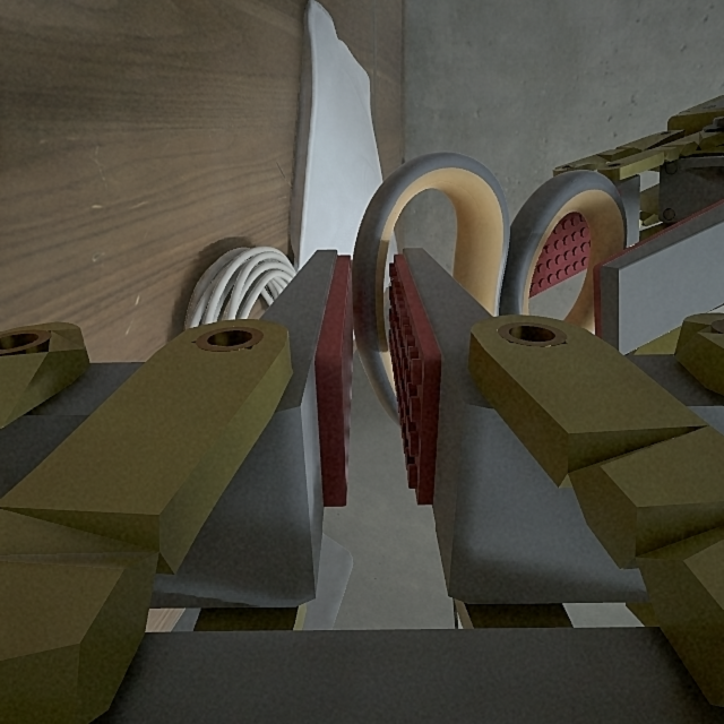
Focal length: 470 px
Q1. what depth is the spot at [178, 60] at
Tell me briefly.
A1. Depth: 0.281 m.

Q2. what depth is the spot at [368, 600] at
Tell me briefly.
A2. Depth: 1.515 m.

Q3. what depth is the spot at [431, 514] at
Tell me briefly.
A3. Depth: 1.309 m.

